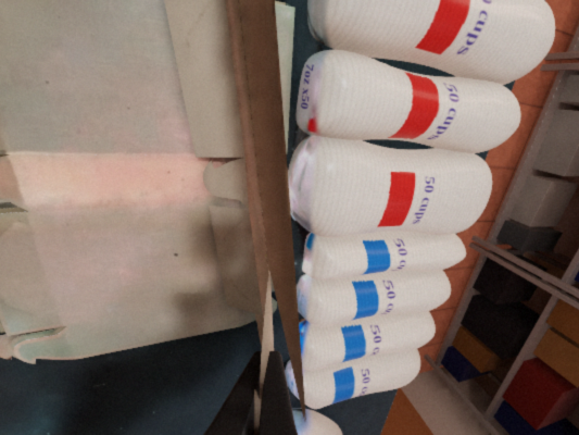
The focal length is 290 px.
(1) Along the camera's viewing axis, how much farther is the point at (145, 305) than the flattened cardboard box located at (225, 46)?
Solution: From the viewpoint, the point at (145, 305) is farther than the flattened cardboard box located at (225, 46) by approximately 0.110 meters.
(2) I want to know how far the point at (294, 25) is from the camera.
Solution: Looking through the camera, the point at (294, 25) is about 0.289 meters away.
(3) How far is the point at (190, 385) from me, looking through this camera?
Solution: The distance from the camera to the point at (190, 385) is 0.438 meters.
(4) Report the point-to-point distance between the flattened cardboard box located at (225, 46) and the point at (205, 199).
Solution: Straight-line distance, the flattened cardboard box located at (225, 46) to the point at (205, 199): 0.149 meters.
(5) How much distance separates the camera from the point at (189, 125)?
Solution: The distance from the camera to the point at (189, 125) comes out to 0.274 meters.
